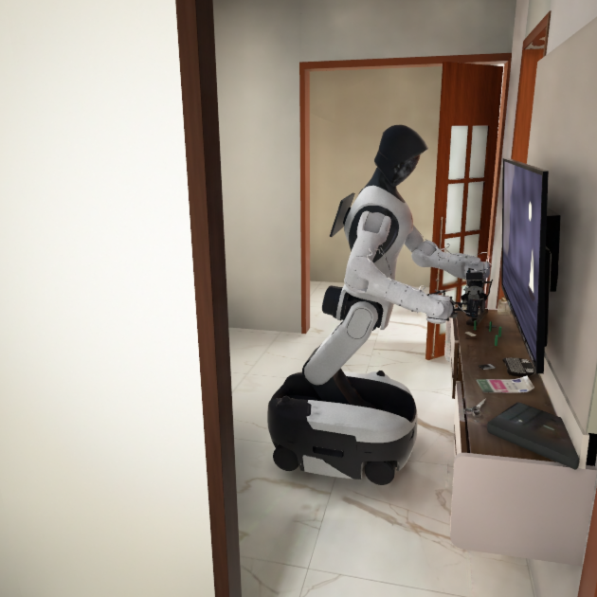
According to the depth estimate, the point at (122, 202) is 1.23 m from the camera.
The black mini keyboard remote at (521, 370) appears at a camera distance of 1.92 m.
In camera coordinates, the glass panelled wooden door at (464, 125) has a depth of 3.64 m.
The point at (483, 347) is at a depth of 2.20 m.
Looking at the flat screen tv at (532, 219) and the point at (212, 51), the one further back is the flat screen tv at (532, 219).
